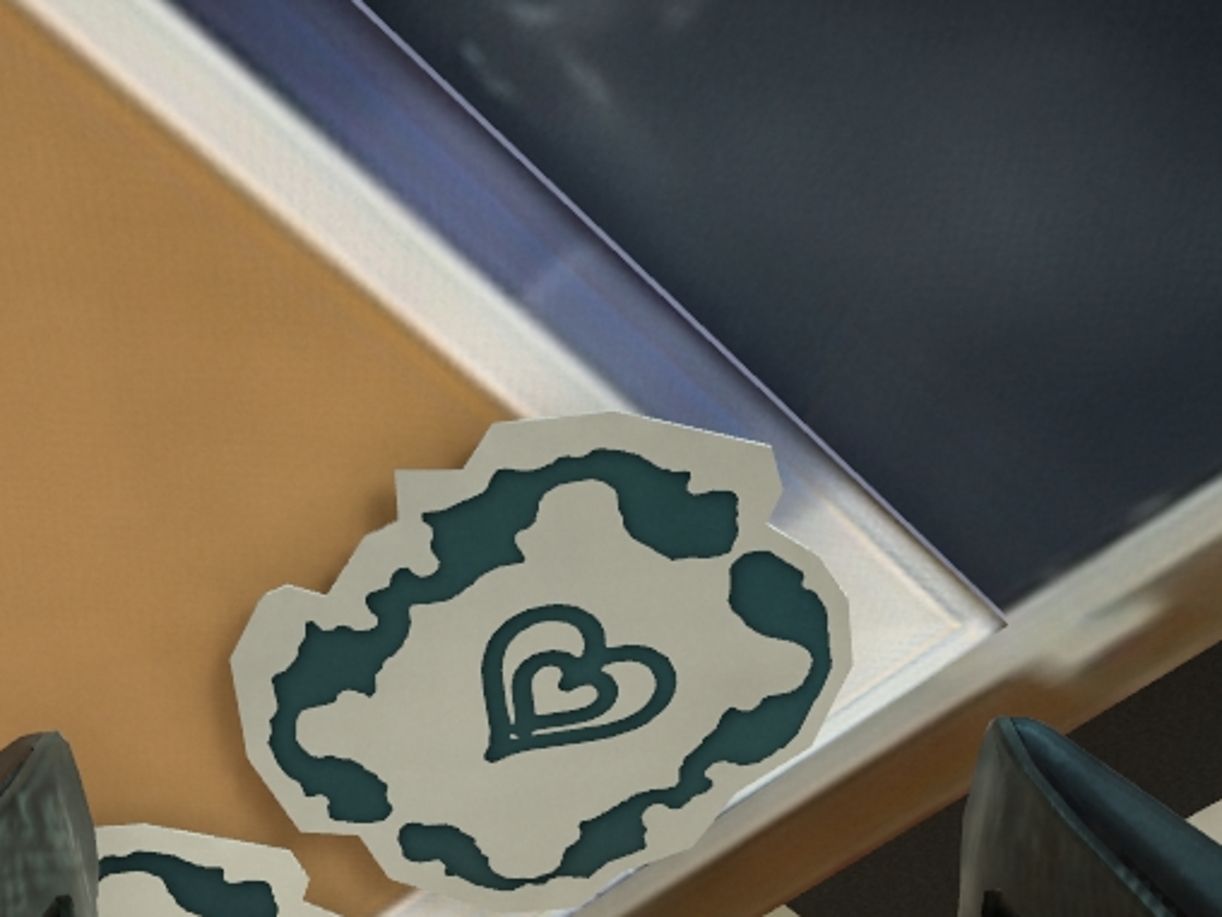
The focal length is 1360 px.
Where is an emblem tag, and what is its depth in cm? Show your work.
Position in the image: (619, 651)
Opposite edges: (276, 801), (781, 531)
Span in the image = √((781 - 276)² + (801 - 531)²) = 573 px
Actual span ≈ 5.9 cm
Depth = focal length × actual span / span in the image = 1360 × 5.9 / 573 = 14.0 cm
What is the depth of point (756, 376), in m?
0.119
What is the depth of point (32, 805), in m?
0.092
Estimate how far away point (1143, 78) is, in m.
0.104
